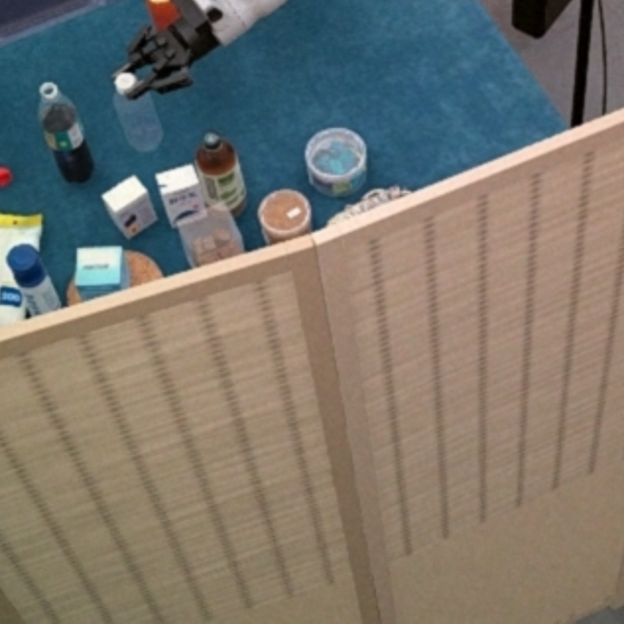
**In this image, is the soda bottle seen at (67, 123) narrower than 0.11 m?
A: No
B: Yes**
B

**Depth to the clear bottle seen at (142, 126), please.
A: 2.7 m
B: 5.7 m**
A

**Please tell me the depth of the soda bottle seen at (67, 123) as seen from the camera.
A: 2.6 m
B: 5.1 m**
A

